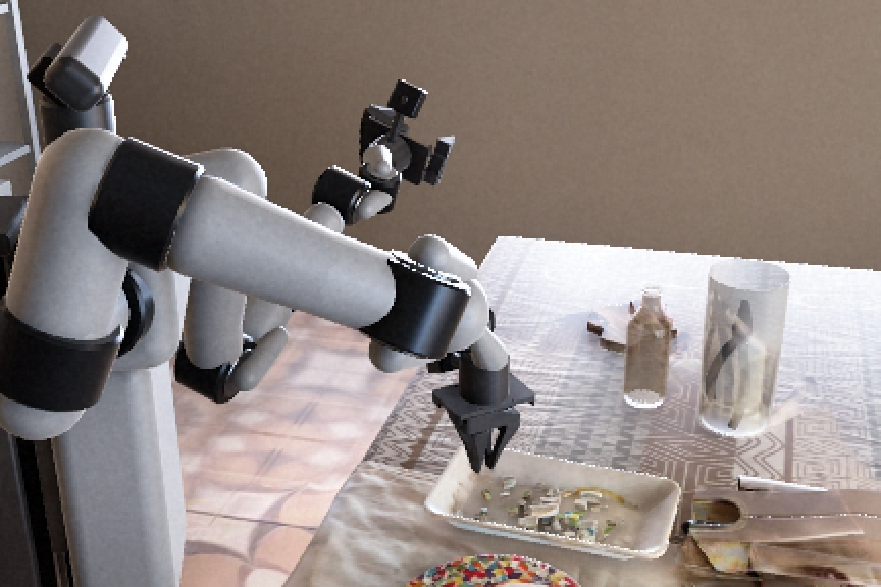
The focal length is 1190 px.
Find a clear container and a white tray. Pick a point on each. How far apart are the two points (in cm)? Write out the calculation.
Clear container: at (745, 298), depth ≈ 145.1 cm
White tray: at (637, 537), depth ≈ 133.2 cm
Difference across the image ≈ 30.4 cm
Depth difference = 145.1 - 133.2 = 11.9 cm
Straight-line distance = √(difference across the image² + depth difference²) = √(30.4² + 11.9²) = 32.6 cm
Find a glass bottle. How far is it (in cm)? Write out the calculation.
Position in the image: (639, 388)
Edges: (643, 407), (651, 295)
Size in pixels = √((651 - 643)² + (407 - 295)²) = 112 px
Real size ≈ 15.6 cm
Distance from the camera = focal length × real size / size in pixels = 1190 × 15.6 / 112 = 165.8 cm
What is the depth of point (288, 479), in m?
2.892
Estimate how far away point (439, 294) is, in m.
0.936
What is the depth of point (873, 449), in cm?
151.4
